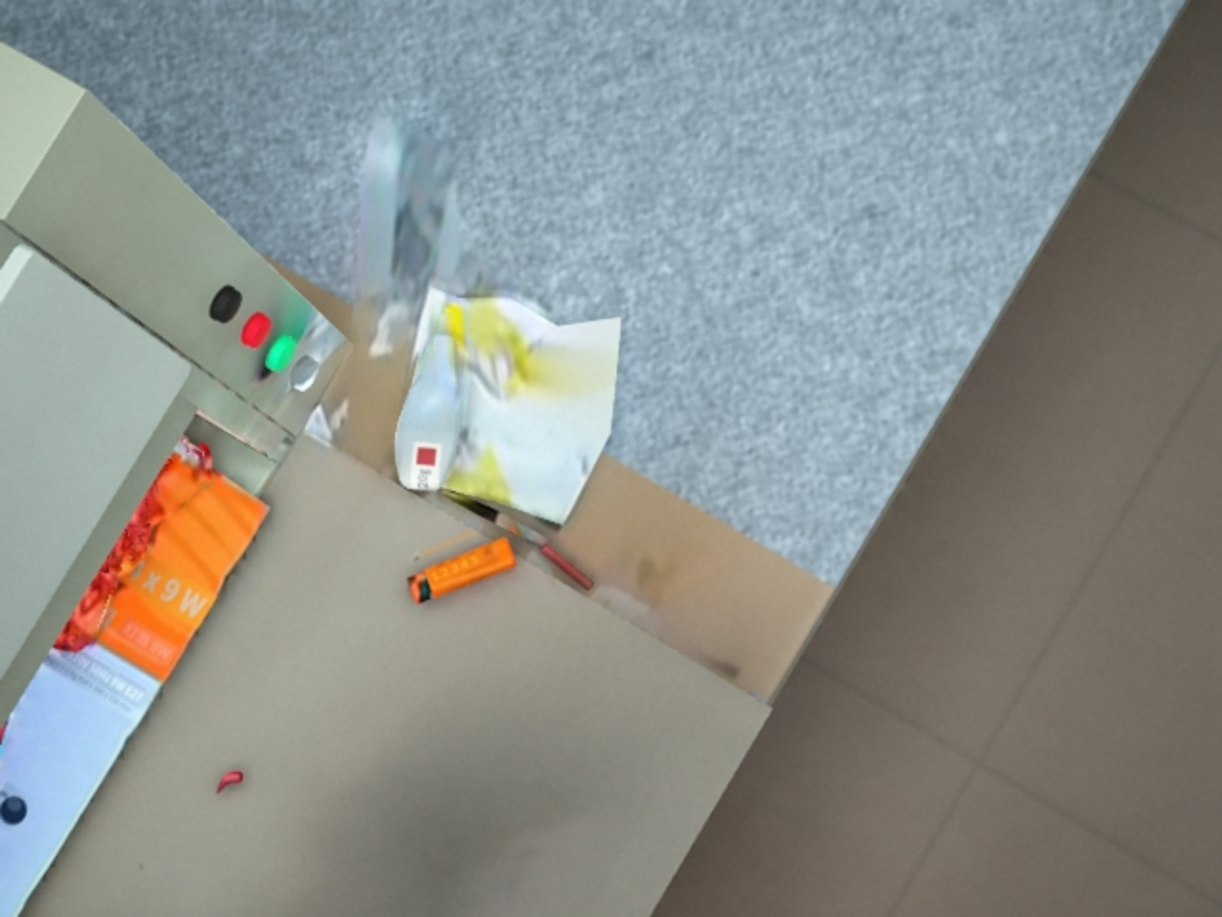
- need width of the white glue bottle
Give it in centimetres. Roughly is fine. Use a full sentence.
- In reality, the white glue bottle is 4 centimetres wide.
- Please compute the straight-line distance between the white glue bottle @ (424, 434) and the flattened printed carton @ (146, 623). Give it in centimetres. Roughly is fine. Use a full sentence.
- A string stretched from the white glue bottle @ (424, 434) to the flattened printed carton @ (146, 623) would measure 26 centimetres.
- Check the length of the white glue bottle. Give it in centimetres. Roughly is fine. Use a full sentence.
- In the real world, the longest dimension of the white glue bottle is about 12 centimetres.
